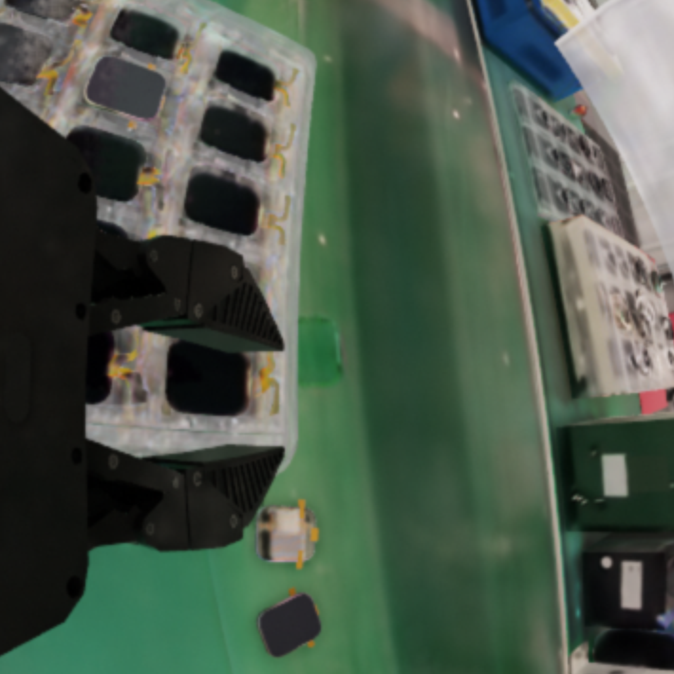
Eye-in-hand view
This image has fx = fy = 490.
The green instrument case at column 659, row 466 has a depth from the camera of 445mm.
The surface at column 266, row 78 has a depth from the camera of 294mm.
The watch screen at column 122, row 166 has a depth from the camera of 227mm.
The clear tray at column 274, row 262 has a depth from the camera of 274mm.
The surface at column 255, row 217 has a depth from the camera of 272mm.
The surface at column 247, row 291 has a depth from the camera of 179mm.
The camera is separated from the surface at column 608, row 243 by 611mm.
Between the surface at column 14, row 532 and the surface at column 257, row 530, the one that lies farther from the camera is the surface at column 257, row 530.
